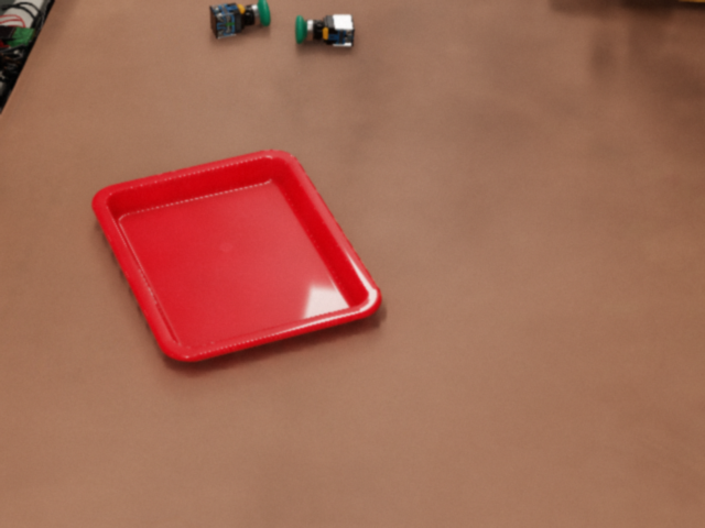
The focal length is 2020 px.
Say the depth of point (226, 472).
That's 212cm.
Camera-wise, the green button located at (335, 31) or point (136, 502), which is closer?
Point (136, 502) is the nearer one.
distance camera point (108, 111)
261cm.
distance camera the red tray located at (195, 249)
240cm.
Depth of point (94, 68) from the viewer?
Approximately 269cm.
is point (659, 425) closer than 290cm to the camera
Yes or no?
Yes
